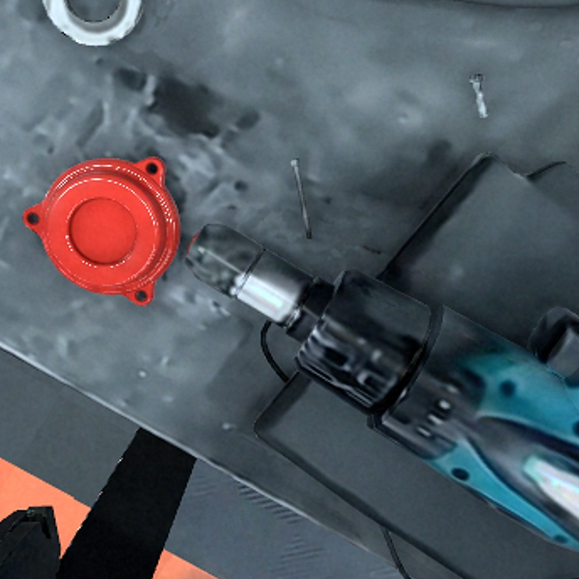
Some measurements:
The red round cap measures 6.1 cm across.
The vector from the metal washer ring located at x=115, y=24 to the red round cap located at x=127, y=228 has a length of 8.7 cm.
The red round cap sits 30.5 cm from the camera.
